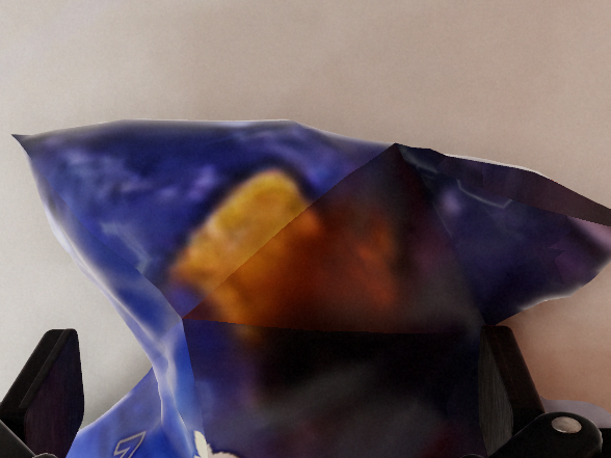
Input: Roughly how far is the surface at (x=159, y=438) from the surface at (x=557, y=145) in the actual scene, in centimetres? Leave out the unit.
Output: 11.9
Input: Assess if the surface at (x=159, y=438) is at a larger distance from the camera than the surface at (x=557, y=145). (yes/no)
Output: no
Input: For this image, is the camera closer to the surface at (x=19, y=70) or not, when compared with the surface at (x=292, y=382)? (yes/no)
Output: no
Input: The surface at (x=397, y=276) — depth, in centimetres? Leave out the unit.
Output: 18.0
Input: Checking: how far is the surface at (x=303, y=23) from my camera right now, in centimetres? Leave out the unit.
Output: 24.0
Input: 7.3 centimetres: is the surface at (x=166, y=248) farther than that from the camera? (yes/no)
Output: yes
